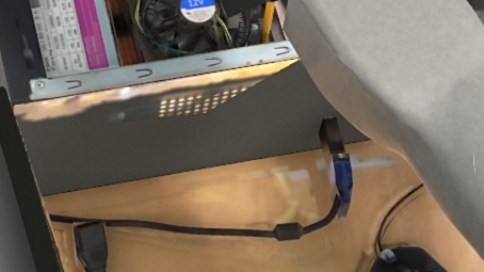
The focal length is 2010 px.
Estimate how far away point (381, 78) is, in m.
1.258
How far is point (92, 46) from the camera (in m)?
1.569
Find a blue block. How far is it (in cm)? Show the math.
Pixel: (339, 181)
Edge pixels: (328, 117), (347, 212)
Apparent size = √((347 − 328)² + (212 − 117)²) = 97 px
Actual size ≈ 8.0 cm
Depth = focal length × actual size ÷ apparent size = 2010 × 8.0 ÷ 97 = 165.8 cm
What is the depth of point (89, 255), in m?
1.624
